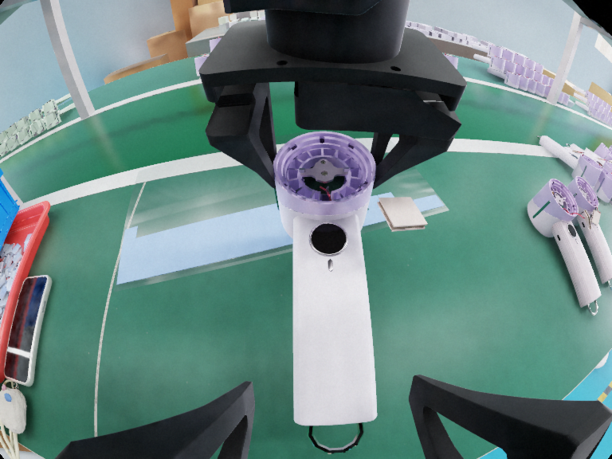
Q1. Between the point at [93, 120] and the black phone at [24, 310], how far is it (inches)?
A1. My estimate is 24.1 inches.

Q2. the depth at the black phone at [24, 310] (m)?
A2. Around 0.185 metres.

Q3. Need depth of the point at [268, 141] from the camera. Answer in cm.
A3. Maybe 15.7 centimetres.

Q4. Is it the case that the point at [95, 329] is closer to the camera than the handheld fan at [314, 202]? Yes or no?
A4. no

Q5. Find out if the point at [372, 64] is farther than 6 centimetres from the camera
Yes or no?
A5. yes

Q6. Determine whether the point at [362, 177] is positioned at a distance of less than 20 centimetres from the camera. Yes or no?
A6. yes

